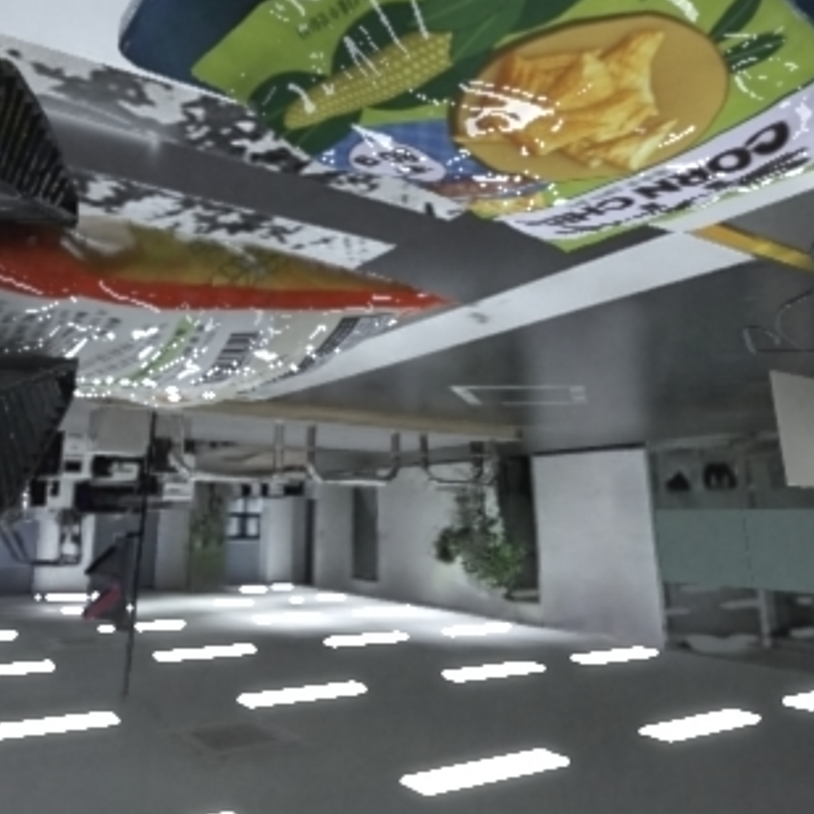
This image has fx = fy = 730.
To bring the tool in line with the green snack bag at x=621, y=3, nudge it right.
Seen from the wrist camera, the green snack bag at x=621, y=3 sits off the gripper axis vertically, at 7.6 centimeters up.
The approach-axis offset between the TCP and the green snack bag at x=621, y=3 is 1.9 centimeters.
